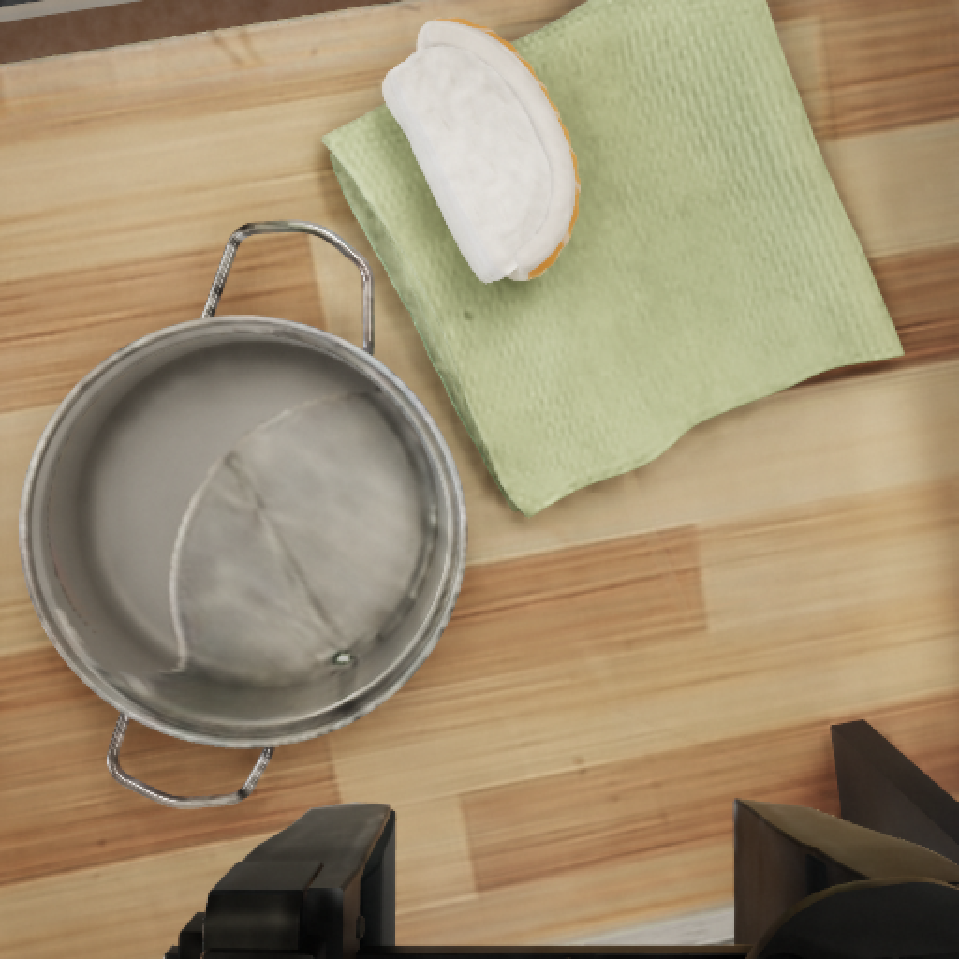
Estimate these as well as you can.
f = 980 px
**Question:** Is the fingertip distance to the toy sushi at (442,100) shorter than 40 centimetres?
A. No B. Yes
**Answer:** B.

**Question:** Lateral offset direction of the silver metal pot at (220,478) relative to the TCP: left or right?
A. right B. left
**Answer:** B.

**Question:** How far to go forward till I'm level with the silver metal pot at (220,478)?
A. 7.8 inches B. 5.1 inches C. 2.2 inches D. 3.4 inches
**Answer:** D.

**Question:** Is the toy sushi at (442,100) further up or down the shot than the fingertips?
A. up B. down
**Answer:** A.

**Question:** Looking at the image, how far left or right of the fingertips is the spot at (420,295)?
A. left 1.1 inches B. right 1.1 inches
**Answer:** A.

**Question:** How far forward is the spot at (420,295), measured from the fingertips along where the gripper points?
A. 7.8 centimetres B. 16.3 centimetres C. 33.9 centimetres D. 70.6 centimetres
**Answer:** A.

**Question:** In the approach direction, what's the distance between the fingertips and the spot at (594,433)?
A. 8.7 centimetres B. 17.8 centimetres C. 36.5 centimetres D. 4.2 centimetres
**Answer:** A.

